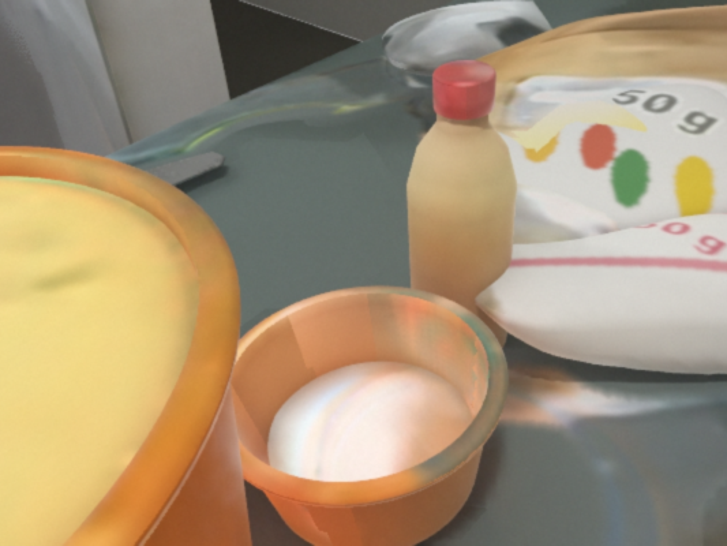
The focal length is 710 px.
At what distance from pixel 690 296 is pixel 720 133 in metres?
0.154

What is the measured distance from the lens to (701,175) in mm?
409

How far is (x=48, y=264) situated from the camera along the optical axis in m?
0.180

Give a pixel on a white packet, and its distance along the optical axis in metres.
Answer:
(724,296), 0.340 metres

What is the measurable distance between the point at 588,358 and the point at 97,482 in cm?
27.5

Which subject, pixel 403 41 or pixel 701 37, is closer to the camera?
pixel 701 37

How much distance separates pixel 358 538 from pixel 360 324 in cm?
10.6

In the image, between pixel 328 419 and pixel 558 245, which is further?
pixel 558 245

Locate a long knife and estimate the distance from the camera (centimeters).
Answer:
(193, 167), 56.4 centimeters

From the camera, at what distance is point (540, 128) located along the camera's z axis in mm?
467

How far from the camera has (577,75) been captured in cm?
52.5

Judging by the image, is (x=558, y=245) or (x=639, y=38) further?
(x=639, y=38)

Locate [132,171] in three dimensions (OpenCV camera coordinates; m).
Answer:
(-0.065, -0.029, 0.203)

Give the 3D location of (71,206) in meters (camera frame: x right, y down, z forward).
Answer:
(-0.081, -0.018, 0.200)

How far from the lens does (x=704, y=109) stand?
1.499ft

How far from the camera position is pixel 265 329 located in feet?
1.090

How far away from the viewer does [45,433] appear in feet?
0.456

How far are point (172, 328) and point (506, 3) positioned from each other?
0.669 metres

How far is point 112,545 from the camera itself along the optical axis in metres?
0.107
